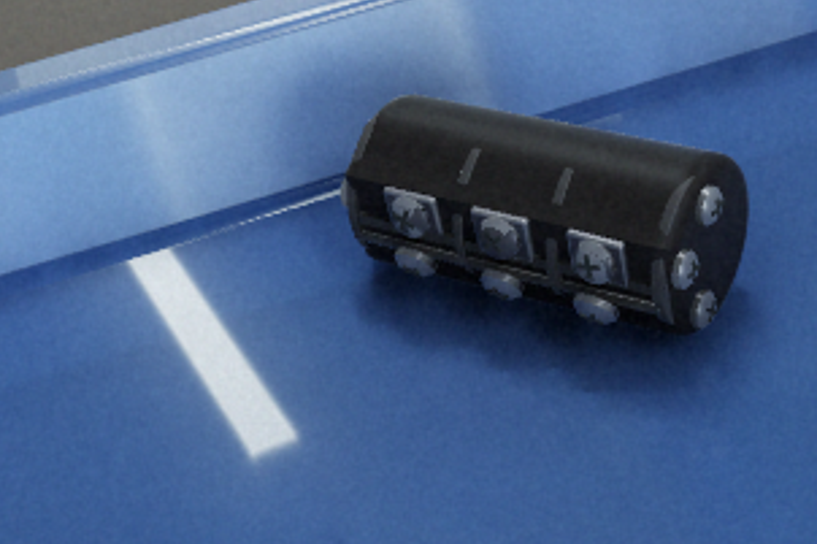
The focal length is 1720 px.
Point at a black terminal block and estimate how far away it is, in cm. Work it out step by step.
Pixel: (647, 261)
Endpoints: (345, 178), (742, 254)
Apparent size = sqrt((742 - 345)^2 + (254 - 178)^2) = 404 px
True size: about 6.5 cm
Distance = focal length * true size / apparent size = 1720 * 6.5 / 404 = 27.7 cm
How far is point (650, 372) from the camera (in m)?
0.264
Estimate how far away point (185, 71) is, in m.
0.315
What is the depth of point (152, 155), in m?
0.317
